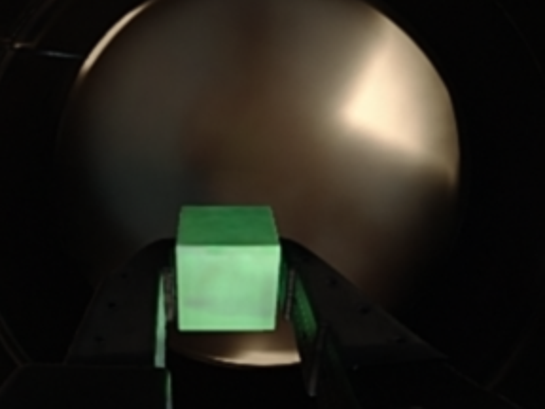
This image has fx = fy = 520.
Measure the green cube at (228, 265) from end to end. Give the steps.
Actual size: about 2.7 cm
Opposite edges: (228, 206), (228, 329)
Apparent size = 329 - 206 = 123 px
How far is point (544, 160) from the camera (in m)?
0.112
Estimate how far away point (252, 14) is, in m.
0.144
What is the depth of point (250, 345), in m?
0.173
